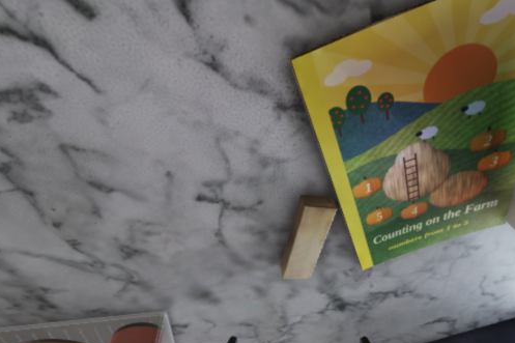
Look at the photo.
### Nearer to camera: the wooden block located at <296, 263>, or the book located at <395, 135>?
book

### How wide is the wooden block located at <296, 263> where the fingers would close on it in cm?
2.7

